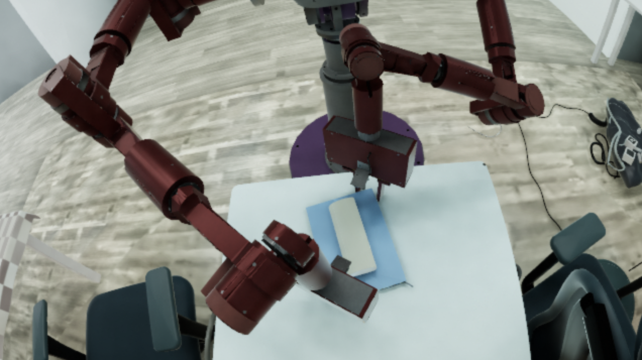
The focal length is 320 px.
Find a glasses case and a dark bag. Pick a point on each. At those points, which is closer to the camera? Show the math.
Glasses case: pixel (353, 252), depth ≈ 56.4 cm
Dark bag: pixel (631, 161), depth ≈ 101.7 cm
Compare the depths: 56.4 < 101.7
Answer: glasses case
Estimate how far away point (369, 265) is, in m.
0.545
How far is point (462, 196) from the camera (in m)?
0.609
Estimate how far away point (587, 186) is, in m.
1.229
